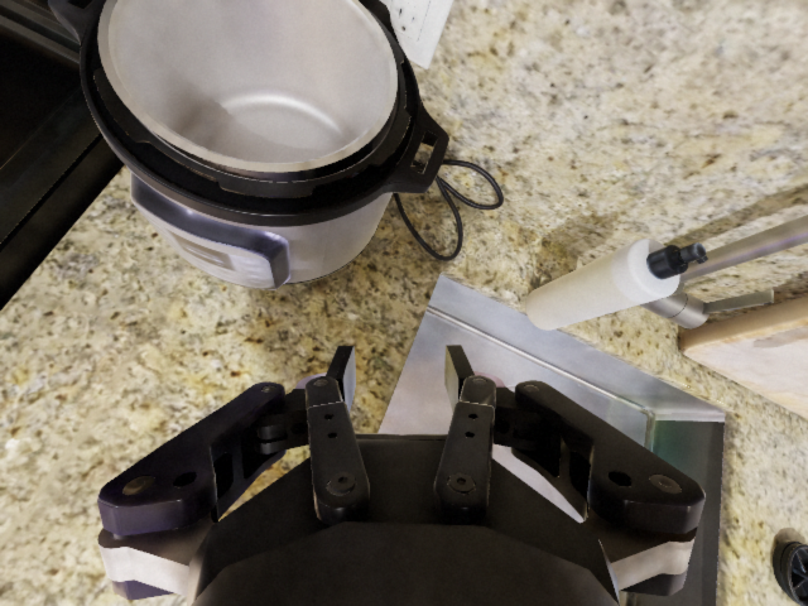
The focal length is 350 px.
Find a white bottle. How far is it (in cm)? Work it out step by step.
Location: (595, 292)
Endpoints: (588, 263), (611, 313)
Apparent span = √((611 - 588)² + (313 - 263)²) = 55 px
Actual span ≈ 6.0 cm
Distance from the camera = focal length · actual span / apparent span = 350 · 6.0 / 55 = 38.2 cm
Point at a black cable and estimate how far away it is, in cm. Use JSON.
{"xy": [441, 182], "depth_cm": 49.8}
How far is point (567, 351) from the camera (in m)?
0.586
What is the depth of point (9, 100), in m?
0.338
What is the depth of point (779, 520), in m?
0.519
